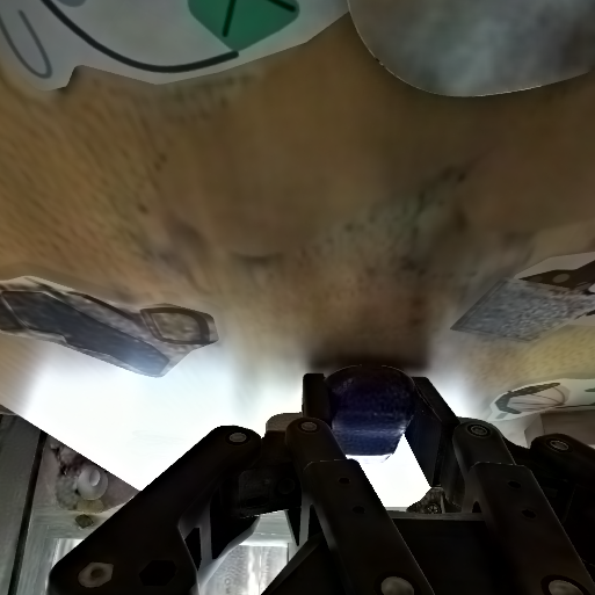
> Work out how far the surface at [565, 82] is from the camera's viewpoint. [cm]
~7.8 cm
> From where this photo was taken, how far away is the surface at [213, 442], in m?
~0.110 m
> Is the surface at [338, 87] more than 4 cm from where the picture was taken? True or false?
true
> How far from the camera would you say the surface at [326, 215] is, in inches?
~4.0 in
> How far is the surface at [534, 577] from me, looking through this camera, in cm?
~6.8 cm
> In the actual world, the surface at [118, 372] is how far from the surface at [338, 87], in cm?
~12.8 cm
